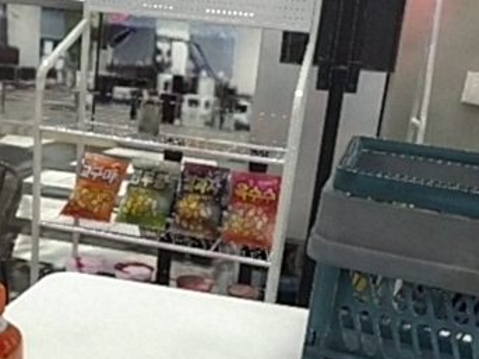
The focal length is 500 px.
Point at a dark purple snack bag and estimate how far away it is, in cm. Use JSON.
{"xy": [196, 192], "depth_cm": 149.4}
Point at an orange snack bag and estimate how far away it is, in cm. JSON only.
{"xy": [87, 192], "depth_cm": 152.7}
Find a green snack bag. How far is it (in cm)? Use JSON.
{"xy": [151, 199], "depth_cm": 150.4}
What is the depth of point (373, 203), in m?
0.327
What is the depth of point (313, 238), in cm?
34.9
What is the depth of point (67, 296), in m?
0.656
